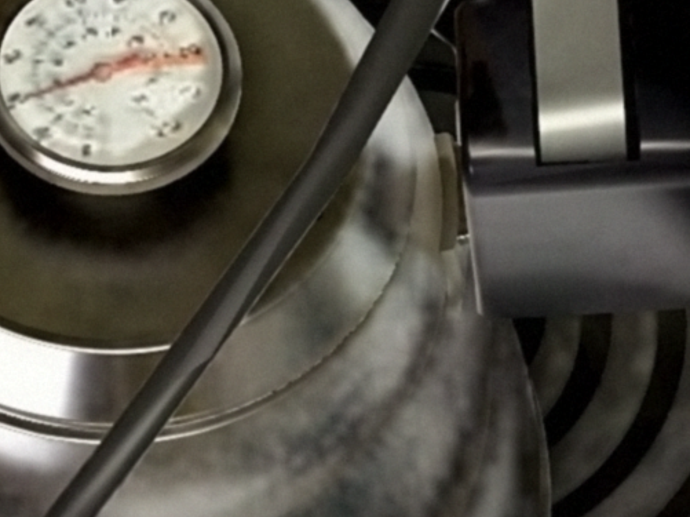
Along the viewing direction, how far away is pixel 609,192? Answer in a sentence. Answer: The z-distance from the camera to pixel 609,192 is 49.5 cm.
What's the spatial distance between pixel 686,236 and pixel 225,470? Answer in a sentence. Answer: The segment joining pixel 686,236 and pixel 225,470 has a length of 13.2 cm.
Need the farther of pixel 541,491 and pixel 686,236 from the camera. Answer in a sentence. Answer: Comparing pixel 686,236 and pixel 541,491, the more distant object is pixel 541,491.
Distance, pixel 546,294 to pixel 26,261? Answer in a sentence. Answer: The direct distance between pixel 546,294 and pixel 26,261 works out to 11.3 cm.
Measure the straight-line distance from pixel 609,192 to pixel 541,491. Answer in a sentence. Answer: Taking depth into account, pixel 609,192 and pixel 541,491 are 23.9 cm apart.
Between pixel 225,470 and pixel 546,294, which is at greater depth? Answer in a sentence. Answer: Of pixel 225,470 and pixel 546,294, the one sitting further away is pixel 225,470.
